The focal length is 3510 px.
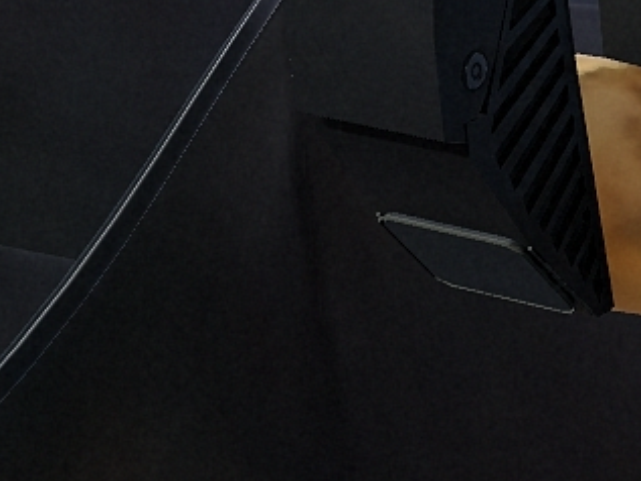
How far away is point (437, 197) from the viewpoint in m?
0.471

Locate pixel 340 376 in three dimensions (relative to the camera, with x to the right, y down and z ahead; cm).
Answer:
(0.4, 3.0, 76.7)

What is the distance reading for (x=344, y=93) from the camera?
1.506 ft

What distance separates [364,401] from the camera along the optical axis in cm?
77.3

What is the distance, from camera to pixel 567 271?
47.8 cm

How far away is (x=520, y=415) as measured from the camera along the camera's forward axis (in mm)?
797

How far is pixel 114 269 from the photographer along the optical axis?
0.644m

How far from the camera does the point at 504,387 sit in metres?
0.792

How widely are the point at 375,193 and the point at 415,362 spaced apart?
0.301 m

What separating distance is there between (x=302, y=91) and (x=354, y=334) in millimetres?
307

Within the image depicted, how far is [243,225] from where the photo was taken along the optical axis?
0.709 m

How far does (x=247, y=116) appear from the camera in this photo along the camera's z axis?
0.705 metres

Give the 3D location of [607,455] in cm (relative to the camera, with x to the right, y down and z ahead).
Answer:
(6.6, 4.9, 80.5)

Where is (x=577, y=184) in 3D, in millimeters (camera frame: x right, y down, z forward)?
(35, -8, 479)
